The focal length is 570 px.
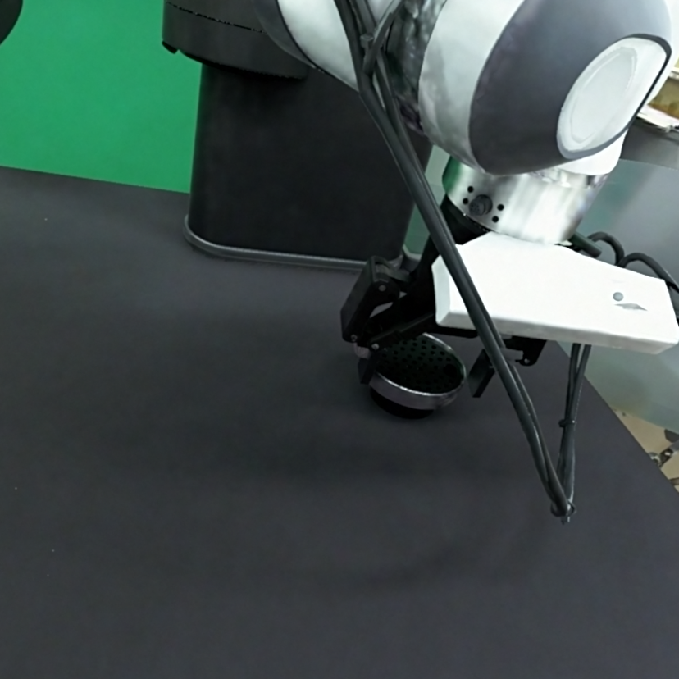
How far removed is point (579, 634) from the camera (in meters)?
0.342

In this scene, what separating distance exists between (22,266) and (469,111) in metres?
0.472

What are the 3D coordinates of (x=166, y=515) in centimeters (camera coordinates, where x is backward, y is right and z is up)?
(-35.4, -10.1, -10.3)

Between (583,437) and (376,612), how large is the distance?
26.6 cm

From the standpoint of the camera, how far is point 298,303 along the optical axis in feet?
1.909

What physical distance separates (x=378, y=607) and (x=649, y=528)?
0.229 metres

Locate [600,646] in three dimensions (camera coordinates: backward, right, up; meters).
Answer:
(-0.338, 0.154, -0.180)

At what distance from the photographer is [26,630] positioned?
0.951 feet

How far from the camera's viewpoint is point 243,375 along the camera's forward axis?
0.473 m

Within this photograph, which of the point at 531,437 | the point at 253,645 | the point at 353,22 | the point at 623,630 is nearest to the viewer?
the point at 353,22

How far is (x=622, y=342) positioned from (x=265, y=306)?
0.351 metres

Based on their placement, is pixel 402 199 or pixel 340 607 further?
pixel 402 199

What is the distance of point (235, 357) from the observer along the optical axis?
490 millimetres

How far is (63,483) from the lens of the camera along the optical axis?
1.176 ft

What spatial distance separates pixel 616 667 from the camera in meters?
0.329

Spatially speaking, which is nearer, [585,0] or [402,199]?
[585,0]

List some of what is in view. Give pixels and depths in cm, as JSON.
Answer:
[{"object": "drip tray", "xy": [406, 402], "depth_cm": 44.6}]

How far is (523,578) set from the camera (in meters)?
0.366
